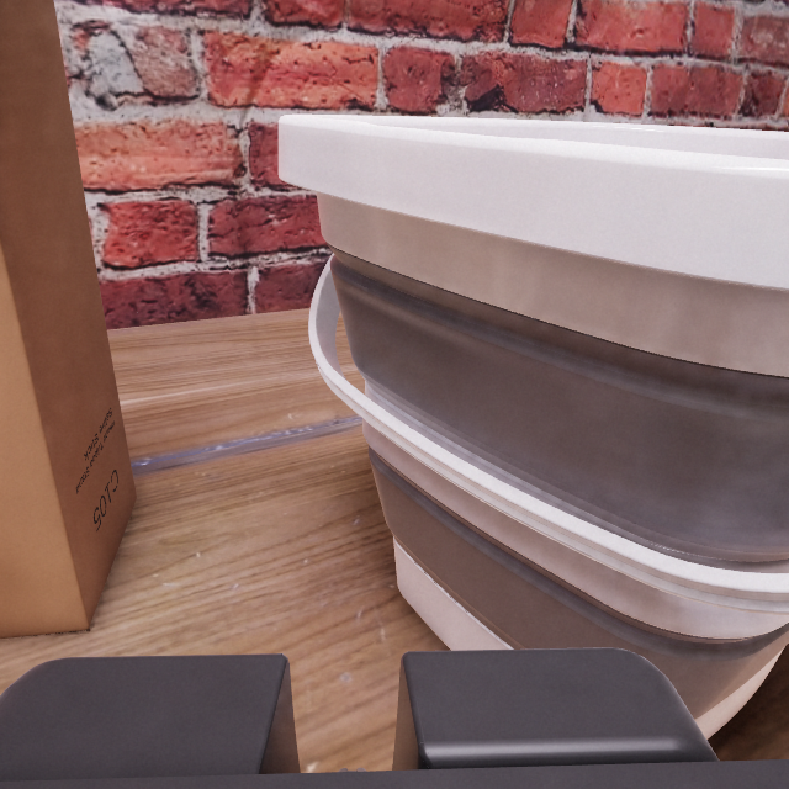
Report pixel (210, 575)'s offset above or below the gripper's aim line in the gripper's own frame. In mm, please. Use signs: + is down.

51

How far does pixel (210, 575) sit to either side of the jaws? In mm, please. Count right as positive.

-69

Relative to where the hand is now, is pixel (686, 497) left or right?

right

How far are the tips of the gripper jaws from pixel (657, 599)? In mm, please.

89

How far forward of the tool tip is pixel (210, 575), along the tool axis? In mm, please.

159

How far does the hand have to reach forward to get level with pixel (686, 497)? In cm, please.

2.0

